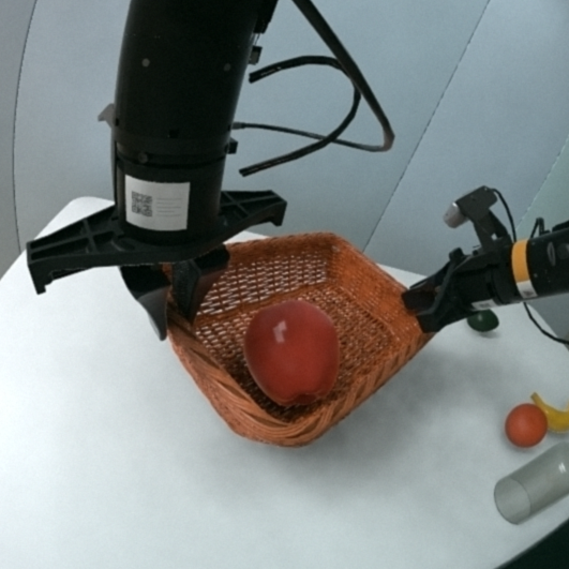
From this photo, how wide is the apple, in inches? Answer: 2.9
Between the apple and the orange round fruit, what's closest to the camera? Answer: apple
